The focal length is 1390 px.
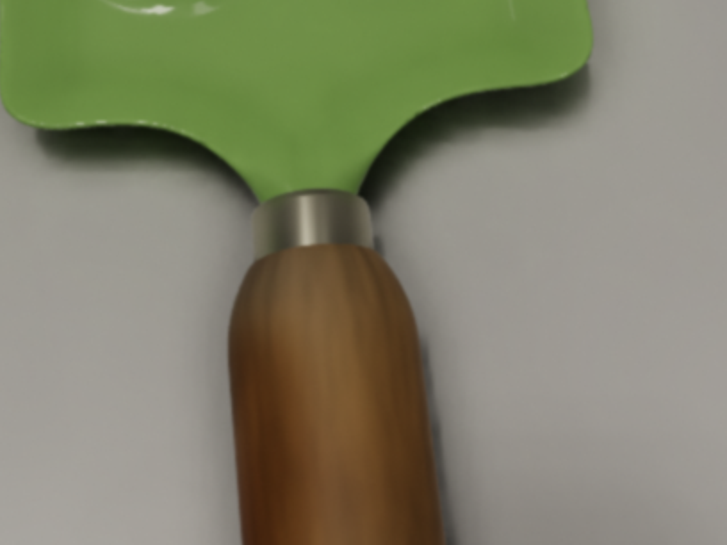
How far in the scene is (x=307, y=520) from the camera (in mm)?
141

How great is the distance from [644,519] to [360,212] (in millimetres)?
48

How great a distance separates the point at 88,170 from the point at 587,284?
2.52 inches

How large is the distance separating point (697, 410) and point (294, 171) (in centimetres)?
5.6

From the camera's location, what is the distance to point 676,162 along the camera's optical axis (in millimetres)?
178

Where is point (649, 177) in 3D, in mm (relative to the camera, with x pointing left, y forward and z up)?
(-36, 177, 12)

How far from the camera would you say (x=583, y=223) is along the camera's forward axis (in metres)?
0.175

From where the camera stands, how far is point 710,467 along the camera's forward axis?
0.166 metres

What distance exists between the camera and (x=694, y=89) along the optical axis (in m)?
0.181

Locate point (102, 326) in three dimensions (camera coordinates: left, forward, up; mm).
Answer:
(32, 169, -7)

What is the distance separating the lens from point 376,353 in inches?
5.81

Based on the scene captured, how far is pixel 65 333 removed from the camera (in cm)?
16.8

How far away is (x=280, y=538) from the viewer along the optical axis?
0.465ft
